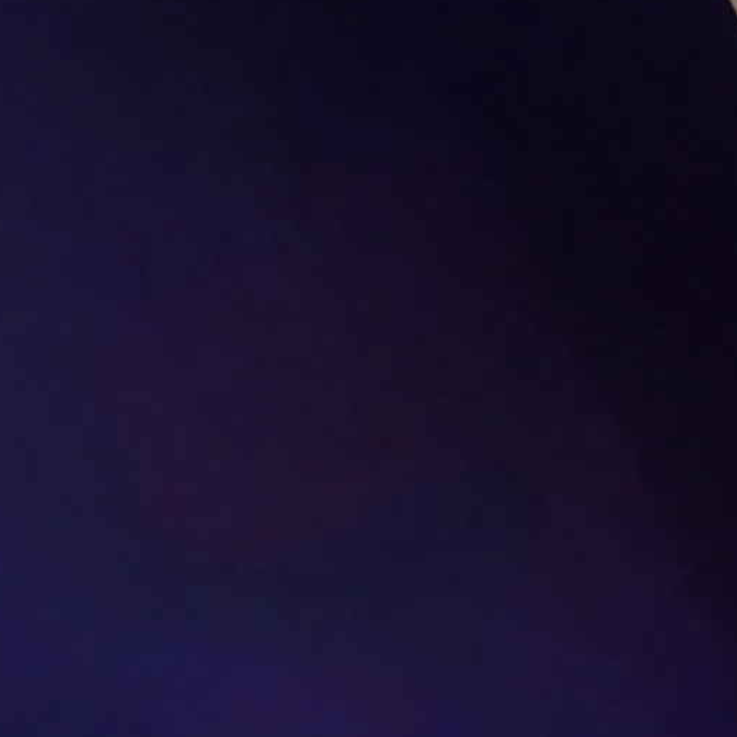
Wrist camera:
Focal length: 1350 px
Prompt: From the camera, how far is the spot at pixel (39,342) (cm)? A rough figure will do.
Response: 13 centimetres

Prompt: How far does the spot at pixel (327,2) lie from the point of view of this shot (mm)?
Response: 136 millimetres

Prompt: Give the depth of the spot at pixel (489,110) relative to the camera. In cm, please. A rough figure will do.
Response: 14 centimetres

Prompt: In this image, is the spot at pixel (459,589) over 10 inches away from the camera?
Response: nope

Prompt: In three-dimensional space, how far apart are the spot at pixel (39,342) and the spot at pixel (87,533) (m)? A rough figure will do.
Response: 0.02 metres

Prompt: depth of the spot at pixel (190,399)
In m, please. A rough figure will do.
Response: 0.13 metres

